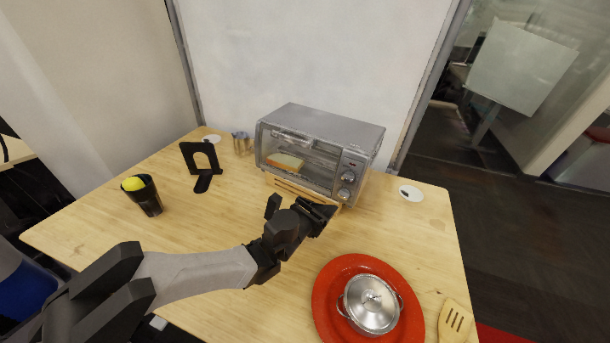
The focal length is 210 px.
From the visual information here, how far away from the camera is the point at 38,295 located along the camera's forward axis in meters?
0.859

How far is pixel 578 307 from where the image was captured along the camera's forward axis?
1.307 metres

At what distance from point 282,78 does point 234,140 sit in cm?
33.2

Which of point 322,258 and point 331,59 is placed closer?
point 322,258

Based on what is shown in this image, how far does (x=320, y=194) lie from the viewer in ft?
2.289

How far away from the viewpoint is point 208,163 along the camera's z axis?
0.899 metres

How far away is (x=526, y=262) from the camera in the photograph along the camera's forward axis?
1.534 meters

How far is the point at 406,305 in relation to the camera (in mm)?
498

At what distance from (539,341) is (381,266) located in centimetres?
143.1

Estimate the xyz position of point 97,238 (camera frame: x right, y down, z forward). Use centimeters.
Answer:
(-59.8, 19.4, 60.9)

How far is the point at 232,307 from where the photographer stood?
0.489 m

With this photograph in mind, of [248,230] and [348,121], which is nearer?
[248,230]

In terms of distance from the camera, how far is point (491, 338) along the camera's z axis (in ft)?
3.796

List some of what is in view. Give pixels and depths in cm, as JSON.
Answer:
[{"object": "wooden slotted spatula", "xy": [452, 336], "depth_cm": 46.0}, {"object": "silver pot lid", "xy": [359, 299], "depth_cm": 46.1}, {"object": "black cup", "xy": [143, 199], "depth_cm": 61.3}, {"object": "grey toaster oven", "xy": [293, 130], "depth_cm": 65.7}, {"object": "black metal bookend", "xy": [203, 187], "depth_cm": 78.6}]

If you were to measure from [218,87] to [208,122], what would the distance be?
227 mm

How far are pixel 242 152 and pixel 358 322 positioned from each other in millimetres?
752

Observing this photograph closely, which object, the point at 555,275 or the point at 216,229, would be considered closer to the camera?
the point at 216,229

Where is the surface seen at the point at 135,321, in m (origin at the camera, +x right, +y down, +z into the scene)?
(-0.193, 0.172, 0.239)
